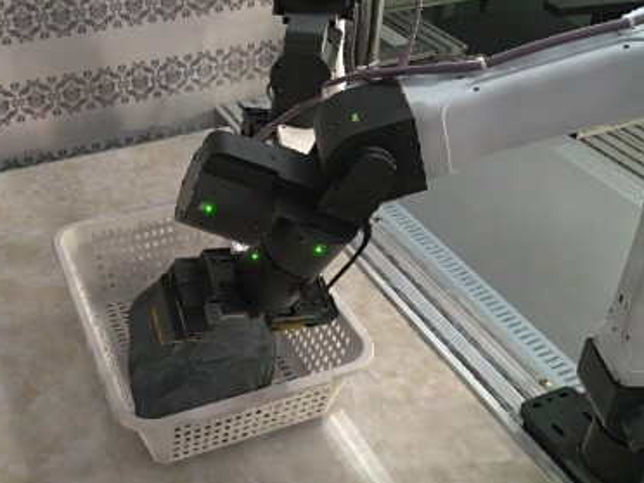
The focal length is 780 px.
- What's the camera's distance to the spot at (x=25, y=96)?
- approximately 124.7 centimetres
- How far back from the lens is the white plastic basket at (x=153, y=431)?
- approximately 67.5 centimetres
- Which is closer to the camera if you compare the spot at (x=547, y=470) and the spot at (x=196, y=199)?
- the spot at (x=196, y=199)
